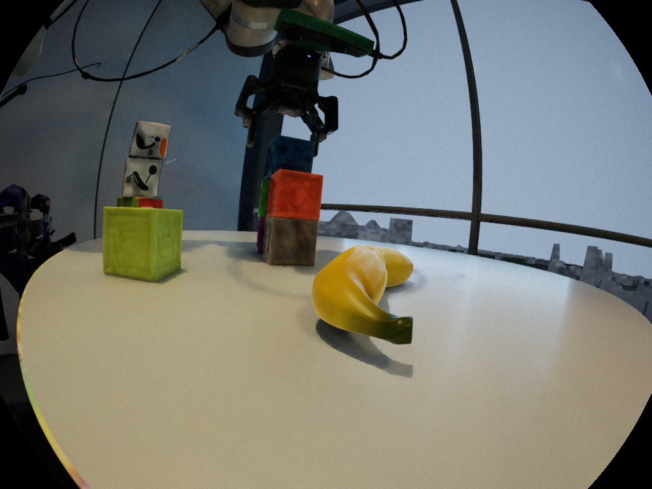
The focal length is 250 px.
I'd like to know how much farther the gray-brown cube at [283, 237] is than the yellow banana at [340, 300] from where the camera is. Give it in cm. Just the number. Answer: 17.7
Say whether the patterned toy cube at [147, 147] sits closer to the lens than the red-orange cube at [306, 188] does. Answer: no
The lime green block at [146, 232] — depth in cm? Just the number. Answer: 14.7
How far from the camera would you say point [91, 270] is in cm? Just the number. Answer: 14.0
Give the depth of point [488, 339] relative to the camera. Give it in cm. Just the number. Answer: 10.8
the depth at point [290, 58] in cm? Just the number. Answer: 27.6
Depth reading at point [582, 309] in cm? Just the number. Answer: 14.1
what is distance of point [328, 302] to the camera
Give it in cm. Just the number. Answer: 9.8
